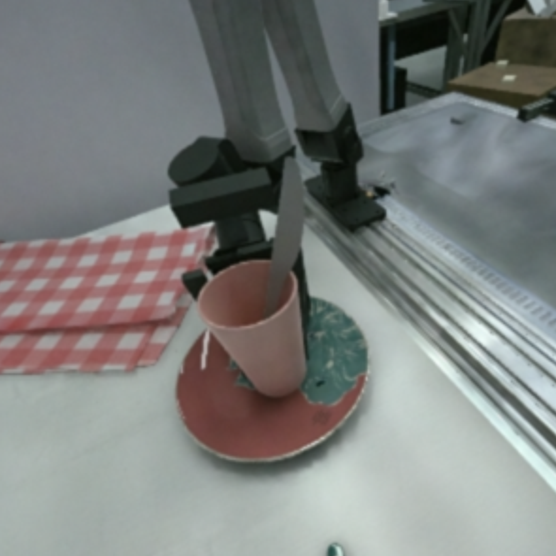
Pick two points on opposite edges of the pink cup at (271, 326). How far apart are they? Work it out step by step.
Real span ≈ 12.7 cm
Endpoints: (225, 269), (305, 368)
Apparent span = sqrt((305 - 225)^2 + (368 - 269)^2) = 127 px
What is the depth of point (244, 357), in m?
0.29
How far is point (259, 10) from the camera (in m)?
0.32
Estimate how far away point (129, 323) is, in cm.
46.2
